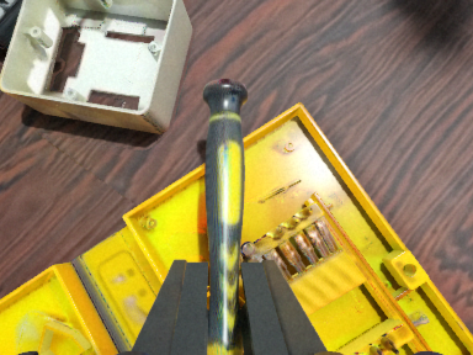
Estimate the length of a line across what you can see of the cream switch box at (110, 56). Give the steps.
True span ~ 8.7 cm
Opposite edges: (11, 39), (183, 69)
Span in pixels = sqrt((183 - 11)**2 + (69 - 39)**2) = 175 px
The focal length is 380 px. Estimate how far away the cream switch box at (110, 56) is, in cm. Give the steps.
Distance = focal length * true span / span in pixels = 380 * 8.7 / 175 = 18.9 cm
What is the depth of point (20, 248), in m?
0.207
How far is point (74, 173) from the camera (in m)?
0.210
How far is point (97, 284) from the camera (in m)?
0.194
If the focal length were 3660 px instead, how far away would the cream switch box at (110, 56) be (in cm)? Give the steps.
Distance = focal length * true span / span in pixels = 3660 * 8.7 / 175 = 182.0 cm
